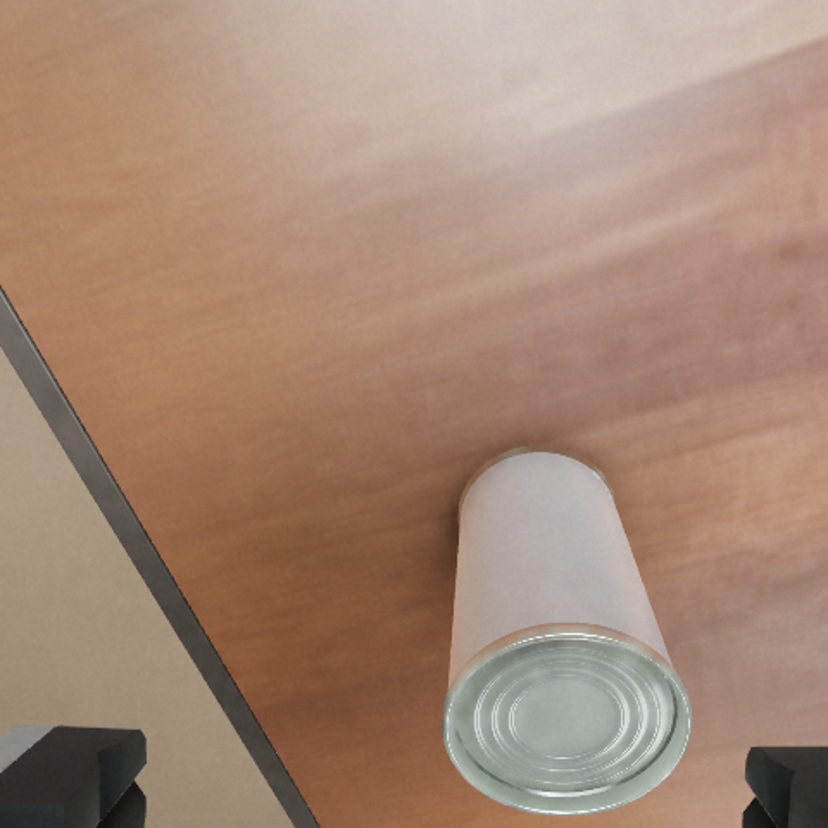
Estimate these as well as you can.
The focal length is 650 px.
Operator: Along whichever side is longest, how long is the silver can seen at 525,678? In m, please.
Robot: 0.097 meters
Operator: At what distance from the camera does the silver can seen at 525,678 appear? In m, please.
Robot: 0.138 meters
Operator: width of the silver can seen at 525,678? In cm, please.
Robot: 5.0 centimeters
